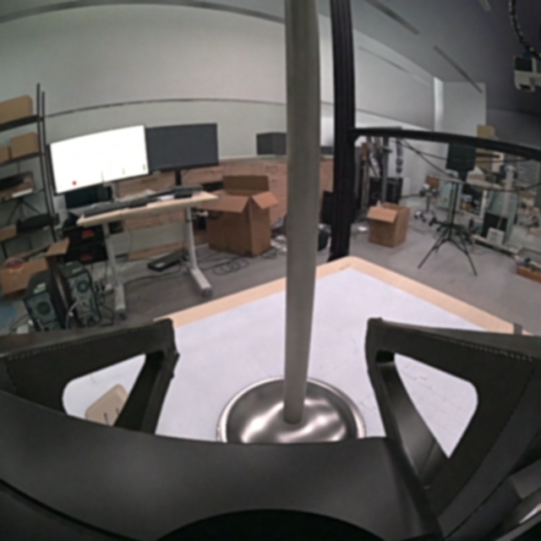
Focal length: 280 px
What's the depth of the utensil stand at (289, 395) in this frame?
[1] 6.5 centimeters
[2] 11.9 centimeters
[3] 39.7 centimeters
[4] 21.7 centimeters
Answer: [4]
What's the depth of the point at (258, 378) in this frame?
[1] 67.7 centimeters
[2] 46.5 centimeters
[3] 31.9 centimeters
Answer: [3]
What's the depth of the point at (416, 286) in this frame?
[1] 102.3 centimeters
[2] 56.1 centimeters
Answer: [2]
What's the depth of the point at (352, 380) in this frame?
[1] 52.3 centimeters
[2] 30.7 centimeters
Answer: [2]
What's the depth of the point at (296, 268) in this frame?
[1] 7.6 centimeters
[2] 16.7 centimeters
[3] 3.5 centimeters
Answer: [2]
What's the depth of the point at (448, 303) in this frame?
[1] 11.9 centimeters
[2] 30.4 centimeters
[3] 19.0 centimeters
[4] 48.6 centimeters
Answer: [4]
